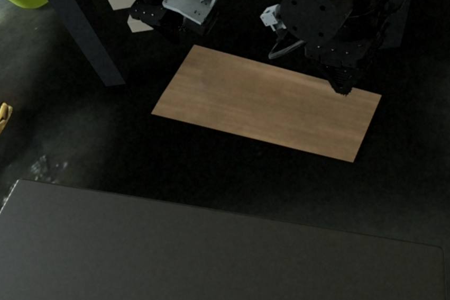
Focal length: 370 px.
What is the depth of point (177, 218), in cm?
31.4
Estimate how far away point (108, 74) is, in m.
0.679
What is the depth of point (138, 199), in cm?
33.5
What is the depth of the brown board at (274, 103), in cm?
61.0
